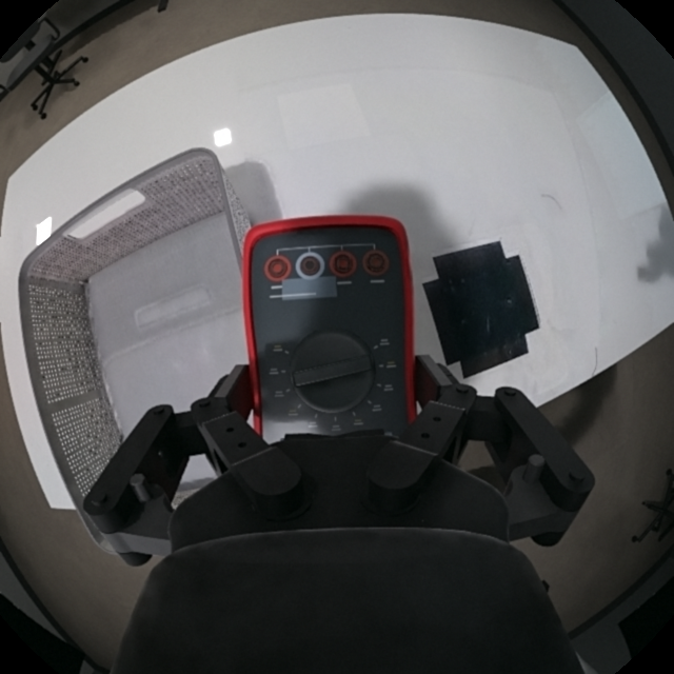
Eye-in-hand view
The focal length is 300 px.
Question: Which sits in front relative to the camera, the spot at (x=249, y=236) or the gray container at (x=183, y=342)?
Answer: the spot at (x=249, y=236)

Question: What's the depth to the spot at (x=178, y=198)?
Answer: 27.3 cm

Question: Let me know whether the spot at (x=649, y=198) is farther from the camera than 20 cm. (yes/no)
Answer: yes

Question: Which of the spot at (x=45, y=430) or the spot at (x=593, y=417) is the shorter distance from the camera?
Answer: the spot at (x=45, y=430)

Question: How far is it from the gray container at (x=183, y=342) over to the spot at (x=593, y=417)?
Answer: 175.7 cm

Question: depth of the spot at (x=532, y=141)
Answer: 34.7 cm

